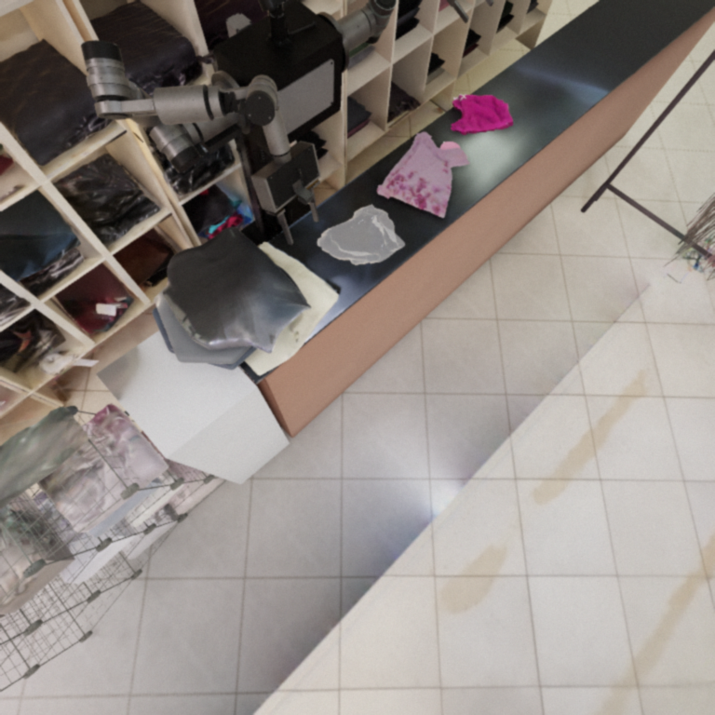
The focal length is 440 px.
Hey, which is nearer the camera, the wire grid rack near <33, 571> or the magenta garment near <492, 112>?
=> wire grid rack
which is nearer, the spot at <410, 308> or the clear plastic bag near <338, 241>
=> clear plastic bag near <338, 241>
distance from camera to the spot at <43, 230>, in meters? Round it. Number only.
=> 1.6
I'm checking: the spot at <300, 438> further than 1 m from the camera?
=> yes
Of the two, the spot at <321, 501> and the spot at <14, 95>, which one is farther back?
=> spot at <321, 501>
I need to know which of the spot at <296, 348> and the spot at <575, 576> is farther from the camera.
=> spot at <575, 576>
